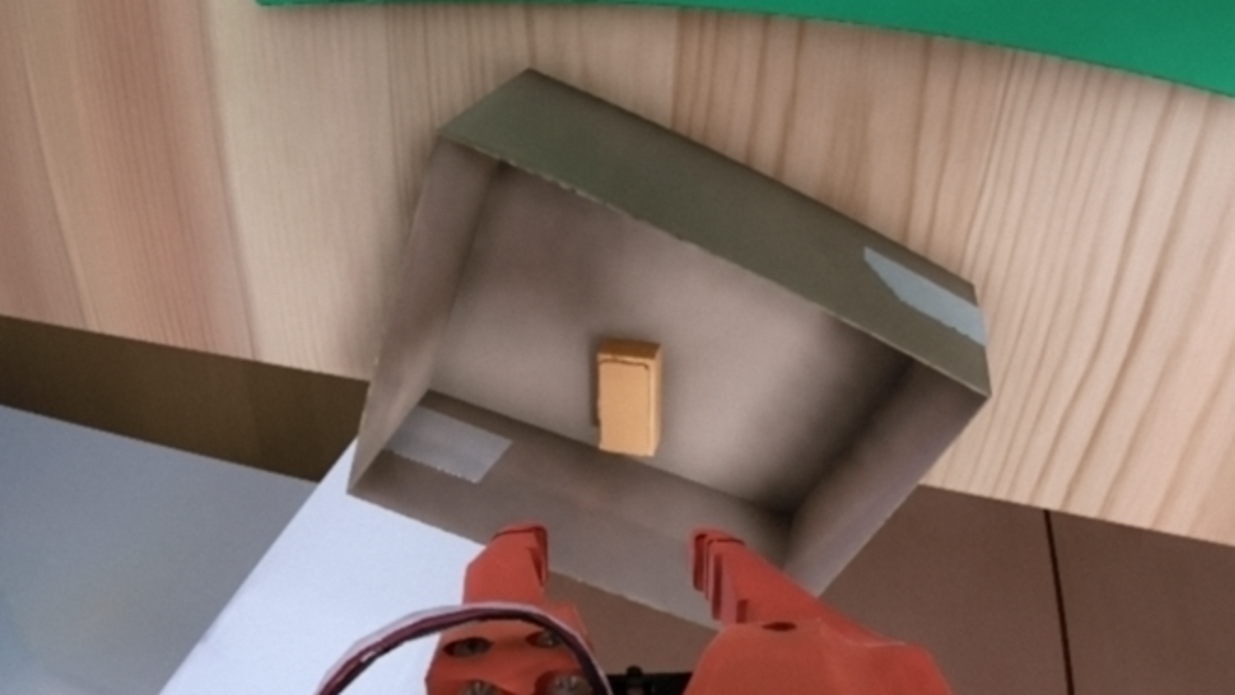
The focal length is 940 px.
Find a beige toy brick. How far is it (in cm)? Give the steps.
Location: (623, 378)
Endpoints: (629, 340), (629, 453)
Span in pixels = 453 − 340 = 113 px
True span ≈ 3.3 cm
Distance from the camera = focal length × true span / span in pixels = 940 × 3.3 / 113 = 27.5 cm
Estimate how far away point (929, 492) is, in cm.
57.7
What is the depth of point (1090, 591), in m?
0.503
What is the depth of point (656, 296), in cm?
25.1
